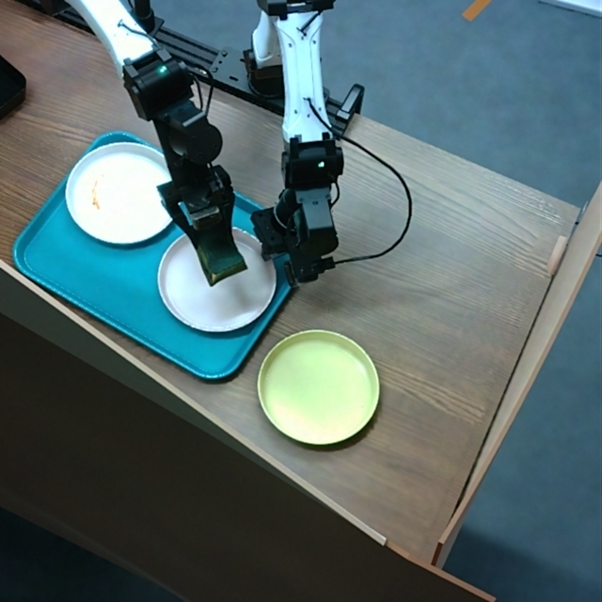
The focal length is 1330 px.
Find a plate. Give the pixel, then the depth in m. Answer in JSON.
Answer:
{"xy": [308, 408], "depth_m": 2.010}

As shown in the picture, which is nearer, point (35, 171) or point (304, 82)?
point (304, 82)

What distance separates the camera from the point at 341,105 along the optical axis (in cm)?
220.1

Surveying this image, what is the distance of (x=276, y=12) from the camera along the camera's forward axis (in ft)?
5.849

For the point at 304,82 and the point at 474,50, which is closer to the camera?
the point at 304,82

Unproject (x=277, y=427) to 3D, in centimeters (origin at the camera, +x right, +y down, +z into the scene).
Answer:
(-3.4, 18.8, 197.4)

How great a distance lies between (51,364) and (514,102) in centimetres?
207.5

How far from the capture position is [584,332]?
2904 millimetres

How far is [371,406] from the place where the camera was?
2.010 meters

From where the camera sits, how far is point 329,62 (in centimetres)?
315.8

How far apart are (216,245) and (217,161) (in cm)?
26.0

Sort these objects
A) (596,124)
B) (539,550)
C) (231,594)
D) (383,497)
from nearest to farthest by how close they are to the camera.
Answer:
(231,594) < (383,497) < (539,550) < (596,124)

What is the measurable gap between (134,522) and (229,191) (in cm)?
51.4

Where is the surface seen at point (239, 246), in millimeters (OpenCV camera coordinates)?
(-98, -86, 2110)

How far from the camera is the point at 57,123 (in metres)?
2.195

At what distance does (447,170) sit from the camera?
2205mm

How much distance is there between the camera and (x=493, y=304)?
2.107 meters

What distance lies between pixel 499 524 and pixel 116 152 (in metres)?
1.134
